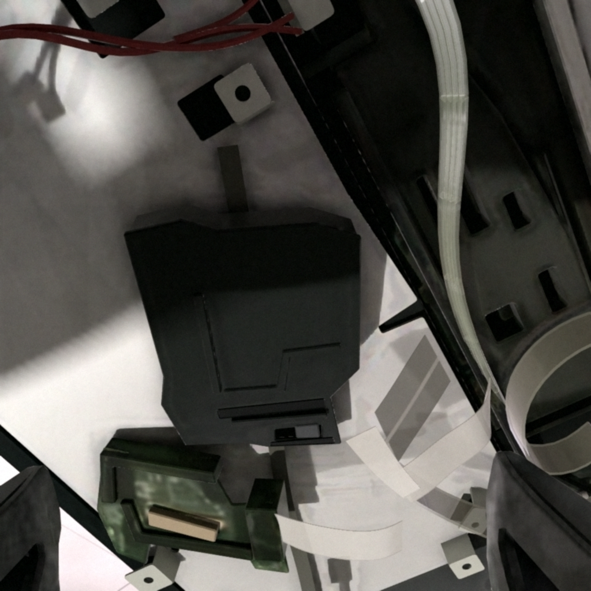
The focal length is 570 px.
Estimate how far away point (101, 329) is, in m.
0.164
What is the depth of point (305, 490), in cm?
20.0
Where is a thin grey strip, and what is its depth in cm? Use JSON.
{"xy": [236, 187], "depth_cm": 14.5}
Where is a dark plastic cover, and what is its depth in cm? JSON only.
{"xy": [266, 279], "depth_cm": 13.7}
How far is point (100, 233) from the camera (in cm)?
15.0
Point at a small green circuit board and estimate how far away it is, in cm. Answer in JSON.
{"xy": [131, 486], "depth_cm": 18.2}
